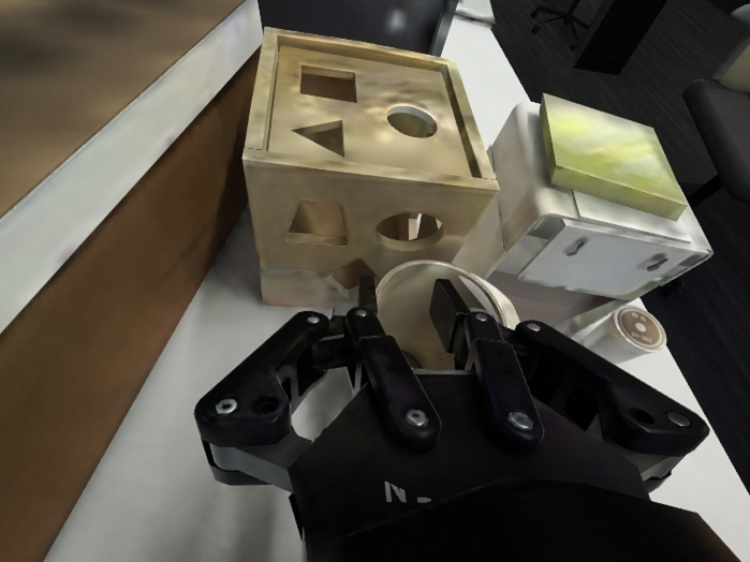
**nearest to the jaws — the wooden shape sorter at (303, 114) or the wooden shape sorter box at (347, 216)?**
the wooden shape sorter box

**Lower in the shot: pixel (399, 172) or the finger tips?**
the finger tips

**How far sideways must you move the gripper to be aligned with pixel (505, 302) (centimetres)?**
right by 7.4 cm

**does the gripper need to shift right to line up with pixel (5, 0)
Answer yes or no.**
no

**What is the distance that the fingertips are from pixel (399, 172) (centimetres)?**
about 6.7 cm

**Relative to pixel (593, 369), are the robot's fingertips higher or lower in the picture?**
higher

